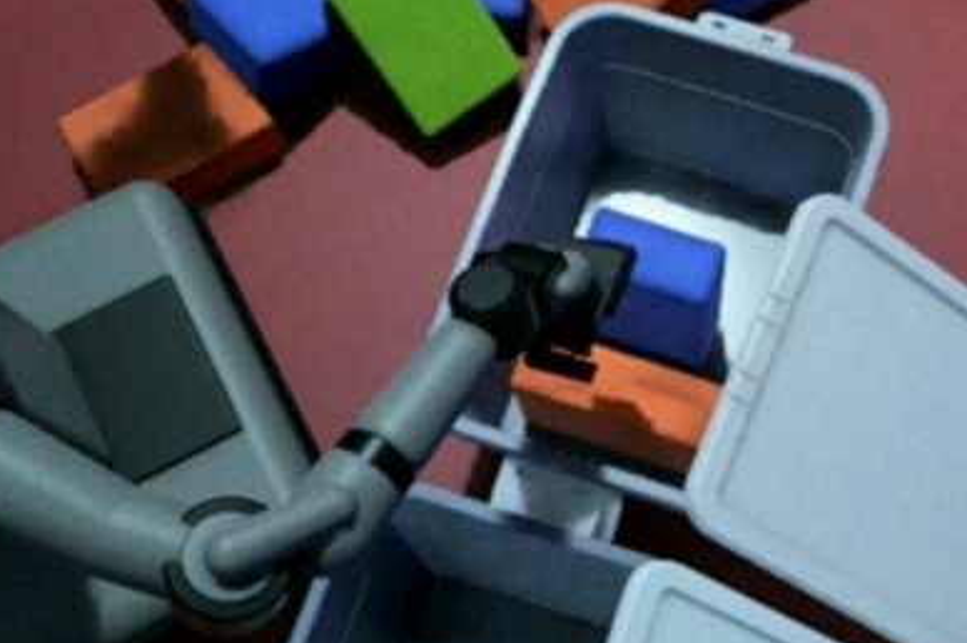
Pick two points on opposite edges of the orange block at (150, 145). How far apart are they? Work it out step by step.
True size ≈ 22.1 cm
Edge pixels: (89, 179), (251, 91)
Apparent size = √((251 − 89)² + (179 − 91)²) = 184 px
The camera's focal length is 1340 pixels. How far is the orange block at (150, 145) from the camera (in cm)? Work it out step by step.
Depth = focal length × true size / apparent size = 1340 × 22.1 / 184 = 160.9 cm
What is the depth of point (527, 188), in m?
1.466
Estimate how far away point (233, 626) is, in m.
0.918
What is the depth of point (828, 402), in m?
1.330
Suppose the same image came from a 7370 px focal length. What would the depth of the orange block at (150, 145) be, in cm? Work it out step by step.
Depth = focal length × true size / apparent size = 7370 × 22.1 / 184 = 885.2 cm
